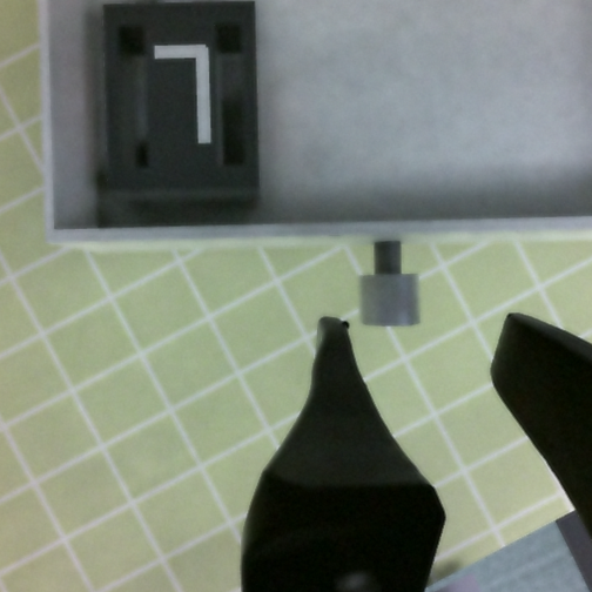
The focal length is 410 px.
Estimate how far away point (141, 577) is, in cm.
25.2
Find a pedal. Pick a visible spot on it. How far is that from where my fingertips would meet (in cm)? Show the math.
Where the fingertips would meet: at (416, 341), depth ≈ 12.0 cm
Pedal: at (186, 112), depth ≈ 13.9 cm
Ahead = object depth - fingertip depth = 13.9 - 12.0 = 1.9 cm
Right of the fingertips ≈ -7.2 cm
Down from the fingertips ≈ -7.5 cm
Straight-line distance = √(ahead² + right² + down²) = √(1.9² + (-7.2)² + (-7.5)²) = 10.6 cm
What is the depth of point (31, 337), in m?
0.251
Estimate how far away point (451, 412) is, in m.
0.253
